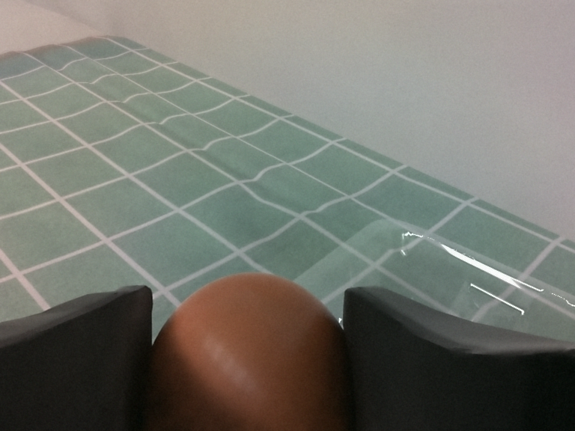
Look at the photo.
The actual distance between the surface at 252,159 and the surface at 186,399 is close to 238 millimeters.
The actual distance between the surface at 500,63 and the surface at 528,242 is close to 87 millimeters.
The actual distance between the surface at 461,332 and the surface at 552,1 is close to 223 millimeters.
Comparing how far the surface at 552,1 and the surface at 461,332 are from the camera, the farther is the surface at 552,1.
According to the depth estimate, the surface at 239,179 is 294 millimeters from the camera.
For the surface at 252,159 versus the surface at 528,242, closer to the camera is the surface at 528,242.
